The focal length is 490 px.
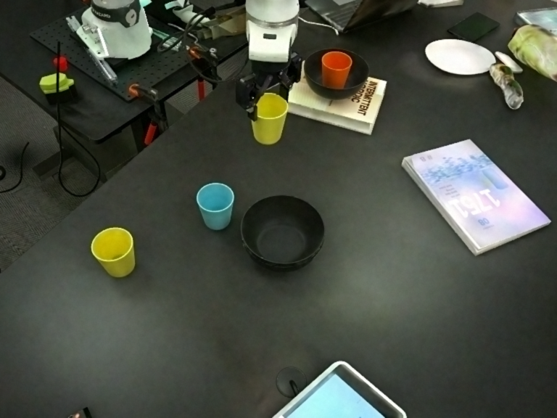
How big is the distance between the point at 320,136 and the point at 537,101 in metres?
0.651

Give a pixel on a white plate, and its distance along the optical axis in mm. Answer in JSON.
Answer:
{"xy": [450, 58], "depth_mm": 1490}

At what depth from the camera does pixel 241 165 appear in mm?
1182

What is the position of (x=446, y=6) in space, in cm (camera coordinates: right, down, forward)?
(58.1, -70.1, 168.0)

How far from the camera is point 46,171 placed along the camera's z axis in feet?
6.408

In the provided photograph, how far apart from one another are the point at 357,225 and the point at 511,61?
82.4 centimetres

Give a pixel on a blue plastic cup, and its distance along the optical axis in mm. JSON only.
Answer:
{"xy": [215, 217], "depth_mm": 1007}

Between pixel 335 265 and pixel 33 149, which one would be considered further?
pixel 33 149

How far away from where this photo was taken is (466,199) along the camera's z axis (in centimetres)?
112.4

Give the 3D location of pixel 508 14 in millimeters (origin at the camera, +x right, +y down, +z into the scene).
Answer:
(788, -668, 1668)

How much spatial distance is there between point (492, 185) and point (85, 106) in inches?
40.73

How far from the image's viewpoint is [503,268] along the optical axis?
3.395ft

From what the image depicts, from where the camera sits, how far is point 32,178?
2070 millimetres

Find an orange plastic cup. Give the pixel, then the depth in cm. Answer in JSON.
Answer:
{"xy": [331, 64], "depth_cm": 128.7}

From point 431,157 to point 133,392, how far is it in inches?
33.44

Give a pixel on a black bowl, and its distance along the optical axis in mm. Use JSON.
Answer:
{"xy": [294, 231], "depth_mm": 1045}

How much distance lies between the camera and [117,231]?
958 mm

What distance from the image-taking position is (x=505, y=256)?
41.51 inches

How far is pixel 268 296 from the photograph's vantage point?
970mm

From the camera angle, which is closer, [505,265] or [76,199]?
[505,265]
